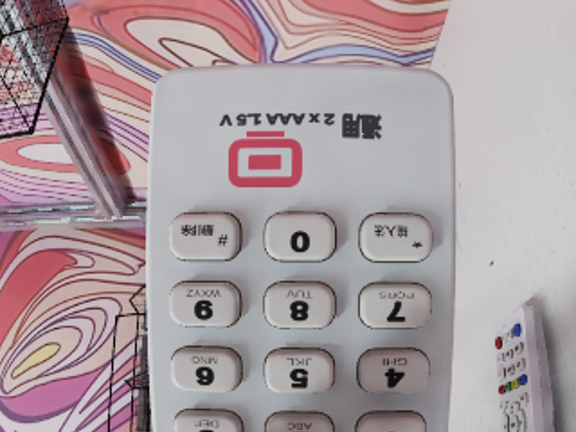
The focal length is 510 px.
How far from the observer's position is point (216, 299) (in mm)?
75

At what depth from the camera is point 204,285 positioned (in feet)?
0.249

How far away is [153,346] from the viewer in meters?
0.077

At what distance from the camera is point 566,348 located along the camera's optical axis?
25.0 cm

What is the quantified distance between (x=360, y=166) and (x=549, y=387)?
0.250 metres

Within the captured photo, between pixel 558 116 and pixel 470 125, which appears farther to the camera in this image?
pixel 470 125

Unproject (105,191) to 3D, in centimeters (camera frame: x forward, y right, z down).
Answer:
(76.5, -28.4, -4.2)

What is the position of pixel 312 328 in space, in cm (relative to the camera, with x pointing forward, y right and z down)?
(7.6, 0.4, 1.7)

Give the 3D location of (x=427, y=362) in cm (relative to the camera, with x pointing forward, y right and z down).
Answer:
(7.4, 2.1, 2.2)

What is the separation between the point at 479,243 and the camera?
0.392 m

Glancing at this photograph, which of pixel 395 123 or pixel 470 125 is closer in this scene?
pixel 395 123

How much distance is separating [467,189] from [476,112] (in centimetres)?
6.8

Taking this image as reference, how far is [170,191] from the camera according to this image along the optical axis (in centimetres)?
7.9

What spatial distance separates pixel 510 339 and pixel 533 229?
0.233ft

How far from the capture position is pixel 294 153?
0.258ft

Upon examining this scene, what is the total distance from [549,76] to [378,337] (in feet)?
0.866

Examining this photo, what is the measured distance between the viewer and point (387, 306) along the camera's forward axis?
7.4cm

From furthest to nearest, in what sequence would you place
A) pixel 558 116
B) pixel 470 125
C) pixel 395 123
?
pixel 470 125, pixel 558 116, pixel 395 123

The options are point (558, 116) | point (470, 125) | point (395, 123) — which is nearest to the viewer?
point (395, 123)

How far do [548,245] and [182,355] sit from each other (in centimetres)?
26.6

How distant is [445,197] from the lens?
3.03 inches

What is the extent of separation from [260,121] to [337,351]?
3.8 centimetres
